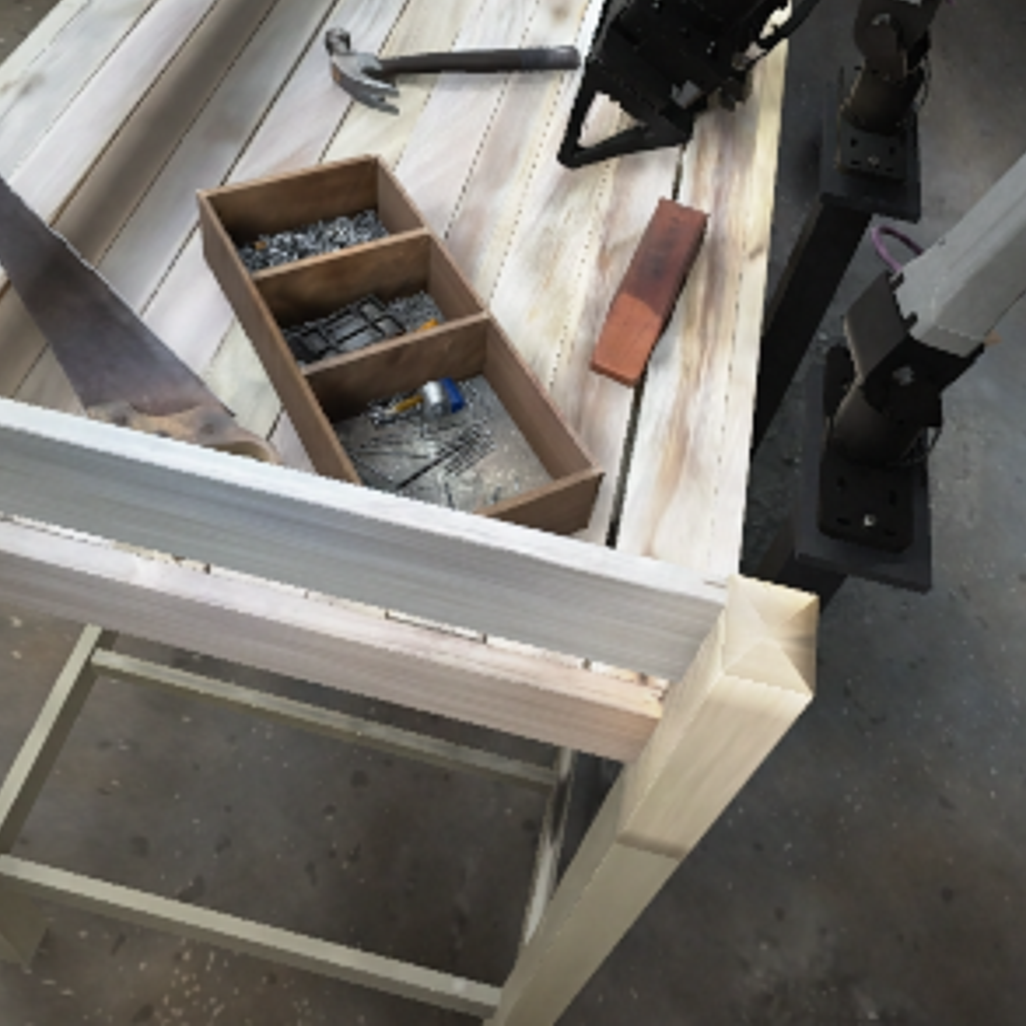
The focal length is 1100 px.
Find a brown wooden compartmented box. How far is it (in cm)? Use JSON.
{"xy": [400, 365], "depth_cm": 84.6}
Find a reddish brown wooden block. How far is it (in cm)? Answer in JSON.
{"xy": [642, 306], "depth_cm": 96.0}
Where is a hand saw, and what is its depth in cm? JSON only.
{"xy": [106, 327], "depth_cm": 88.6}
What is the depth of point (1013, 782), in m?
2.081
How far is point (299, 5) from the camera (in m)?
1.222
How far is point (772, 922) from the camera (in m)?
1.875
